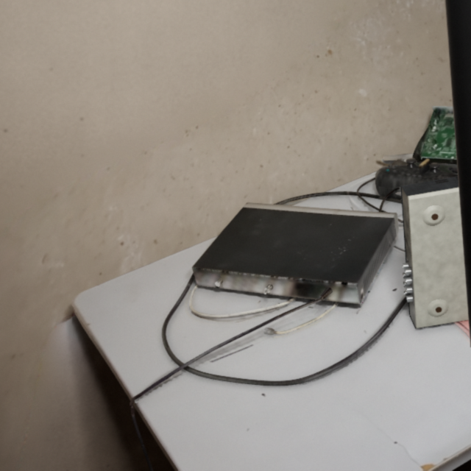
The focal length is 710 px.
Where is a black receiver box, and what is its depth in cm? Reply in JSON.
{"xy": [276, 234], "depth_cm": 112.0}
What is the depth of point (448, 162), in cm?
130.4
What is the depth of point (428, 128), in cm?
136.2
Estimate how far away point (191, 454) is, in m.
0.814
